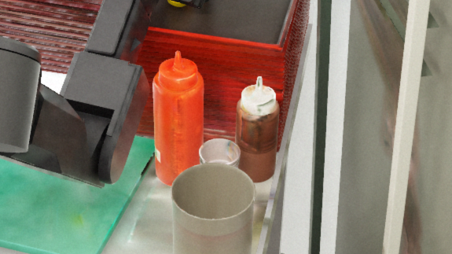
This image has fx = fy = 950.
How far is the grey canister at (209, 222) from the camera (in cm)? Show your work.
Real span ≈ 11.5 cm
Endpoints: (173, 222), (253, 222)
Span in the image = 253 - 173 = 80 px
Depth = focal length × real span / span in the image = 950 × 11.5 / 80 = 136.6 cm
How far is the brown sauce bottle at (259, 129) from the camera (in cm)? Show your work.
Real span ≈ 6.8 cm
Endpoints: (235, 128), (278, 131)
Span in the image = √((278 - 235)² + (131 - 128)²) = 43 px
Depth = focal length × real span / span in the image = 950 × 6.8 / 43 = 150.2 cm
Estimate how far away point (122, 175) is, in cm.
154.3
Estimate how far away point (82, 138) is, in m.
1.201
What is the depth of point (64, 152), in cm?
114.5
